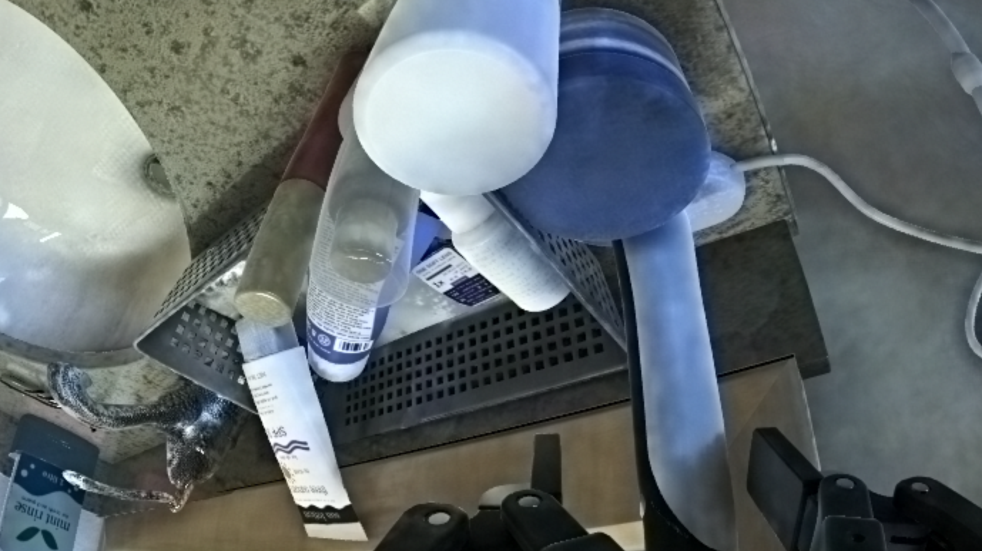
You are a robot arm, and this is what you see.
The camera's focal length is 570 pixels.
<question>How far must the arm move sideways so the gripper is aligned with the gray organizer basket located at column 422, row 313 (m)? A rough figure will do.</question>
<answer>left by 0.11 m</answer>
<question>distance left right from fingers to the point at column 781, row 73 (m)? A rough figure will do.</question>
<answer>right by 0.13 m</answer>
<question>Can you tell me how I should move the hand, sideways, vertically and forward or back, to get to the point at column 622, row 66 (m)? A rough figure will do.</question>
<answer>left by 0.01 m, then up by 0.11 m, then forward by 0.01 m</answer>
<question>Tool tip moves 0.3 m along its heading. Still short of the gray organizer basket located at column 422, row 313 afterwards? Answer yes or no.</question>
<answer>no</answer>
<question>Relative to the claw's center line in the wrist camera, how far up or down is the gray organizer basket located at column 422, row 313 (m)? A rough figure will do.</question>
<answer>up by 0.01 m</answer>
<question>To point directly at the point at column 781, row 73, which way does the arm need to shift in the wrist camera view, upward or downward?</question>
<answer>up</answer>
